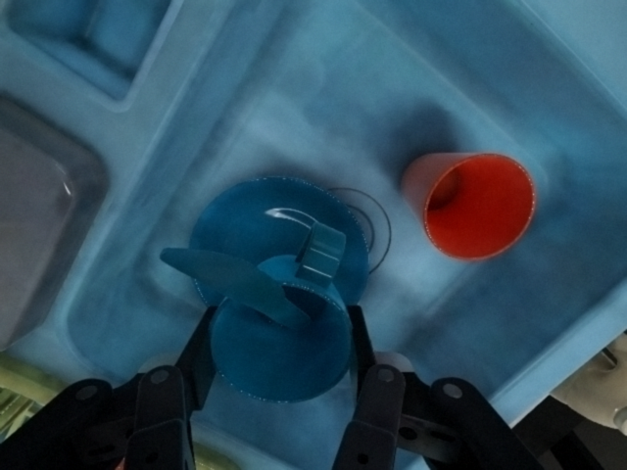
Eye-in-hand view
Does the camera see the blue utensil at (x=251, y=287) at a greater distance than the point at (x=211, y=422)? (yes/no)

No.

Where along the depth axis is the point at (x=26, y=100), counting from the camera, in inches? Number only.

3.9

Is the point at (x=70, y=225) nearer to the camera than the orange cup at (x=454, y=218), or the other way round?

point at (x=70, y=225)

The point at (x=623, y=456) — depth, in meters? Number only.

1.227

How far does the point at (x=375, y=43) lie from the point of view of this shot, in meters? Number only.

0.146

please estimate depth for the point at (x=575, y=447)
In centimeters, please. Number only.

88.9

